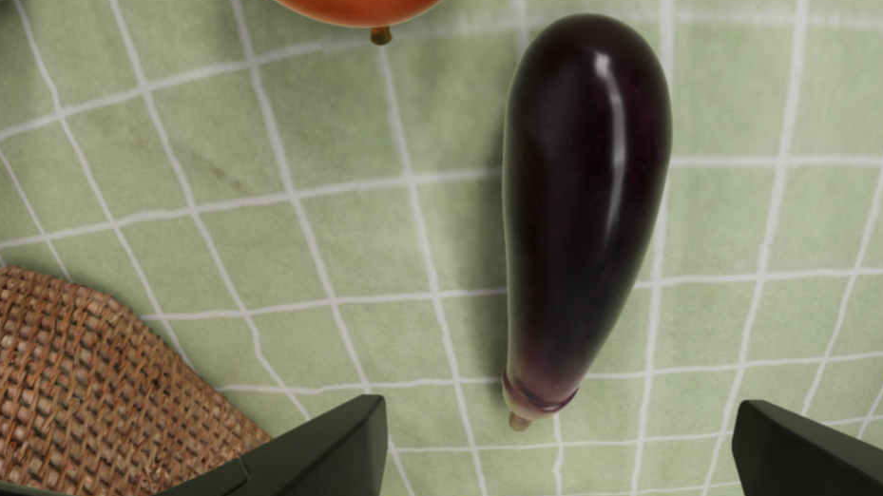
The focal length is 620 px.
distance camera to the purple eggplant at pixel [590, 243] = 14.6 cm
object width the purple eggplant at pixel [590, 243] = 3.9 cm
